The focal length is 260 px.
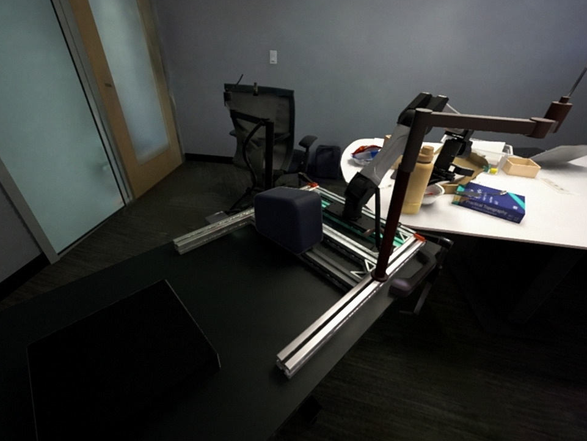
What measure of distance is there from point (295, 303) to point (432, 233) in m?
2.003

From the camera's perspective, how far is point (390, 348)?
1.387 meters

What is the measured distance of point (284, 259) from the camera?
777 millimetres

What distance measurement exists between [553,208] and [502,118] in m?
1.021

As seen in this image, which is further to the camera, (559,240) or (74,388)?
(559,240)

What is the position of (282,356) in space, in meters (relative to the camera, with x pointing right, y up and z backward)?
(-0.021, -0.256, -0.501)

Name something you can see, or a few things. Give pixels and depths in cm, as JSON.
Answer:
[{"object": "dark case", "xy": [278, 221], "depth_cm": 73.9}, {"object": "dark bag", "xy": [325, 170], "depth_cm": 300.1}, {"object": "black cord", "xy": [253, 173], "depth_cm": 92.2}, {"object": "blue book", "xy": [498, 207], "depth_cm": 101.7}, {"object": "small wooden box", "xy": [517, 166], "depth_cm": 136.7}]

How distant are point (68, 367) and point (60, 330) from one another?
0.092 metres

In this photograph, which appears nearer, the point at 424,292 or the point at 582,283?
the point at 424,292

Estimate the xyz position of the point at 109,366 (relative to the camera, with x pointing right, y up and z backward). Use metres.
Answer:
(-0.317, -0.249, -0.459)

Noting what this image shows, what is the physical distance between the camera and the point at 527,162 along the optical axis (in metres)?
1.448

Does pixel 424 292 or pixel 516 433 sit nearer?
pixel 424 292

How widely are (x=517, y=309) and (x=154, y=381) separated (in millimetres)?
1809

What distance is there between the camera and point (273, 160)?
203.7 cm

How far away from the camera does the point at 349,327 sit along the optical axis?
59.7cm

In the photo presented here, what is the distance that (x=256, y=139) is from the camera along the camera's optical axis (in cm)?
203.3

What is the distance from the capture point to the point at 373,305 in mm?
650

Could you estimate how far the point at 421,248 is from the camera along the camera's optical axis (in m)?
0.798
